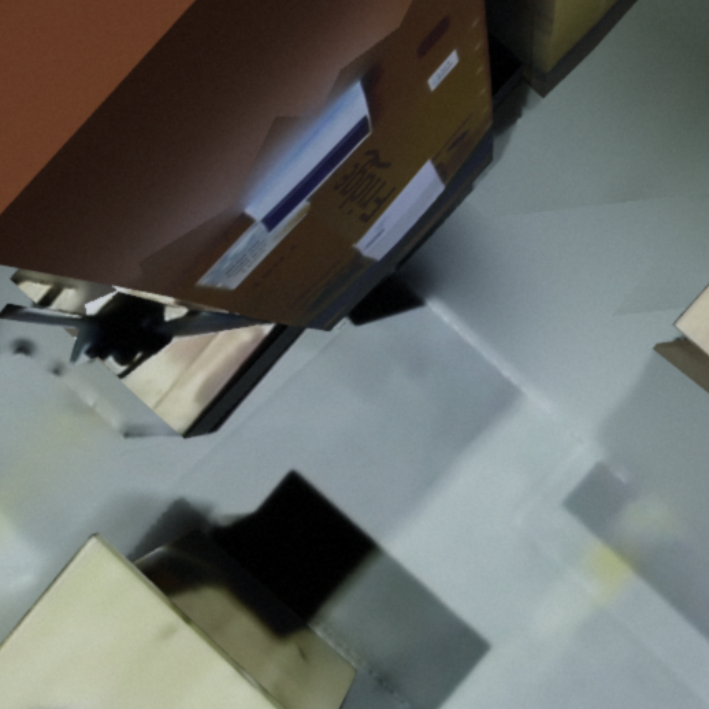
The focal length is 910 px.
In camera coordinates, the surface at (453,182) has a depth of 1960 mm.
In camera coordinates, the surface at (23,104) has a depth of 717 mm.
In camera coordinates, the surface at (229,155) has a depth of 964 mm.
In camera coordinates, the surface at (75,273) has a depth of 902 mm.
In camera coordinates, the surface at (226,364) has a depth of 2246 mm.
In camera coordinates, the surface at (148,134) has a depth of 800 mm.
